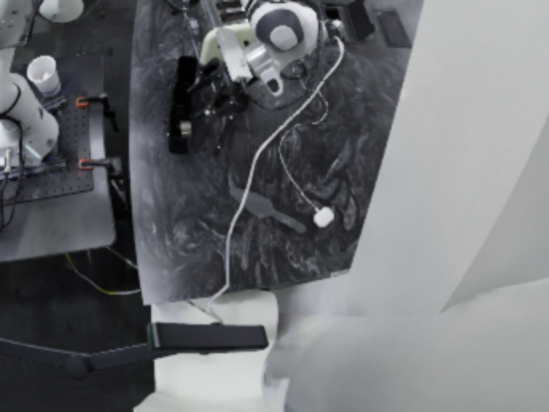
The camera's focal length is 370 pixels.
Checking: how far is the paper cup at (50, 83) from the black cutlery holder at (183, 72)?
0.413 meters
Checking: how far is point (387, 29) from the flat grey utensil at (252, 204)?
0.942 meters
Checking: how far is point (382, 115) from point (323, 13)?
0.480 meters
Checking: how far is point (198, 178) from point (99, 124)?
0.334 meters
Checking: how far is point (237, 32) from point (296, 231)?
0.599 meters
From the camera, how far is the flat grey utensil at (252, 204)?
1.022 meters
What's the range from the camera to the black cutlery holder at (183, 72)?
1.046 meters
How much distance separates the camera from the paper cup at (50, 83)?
0.884 meters
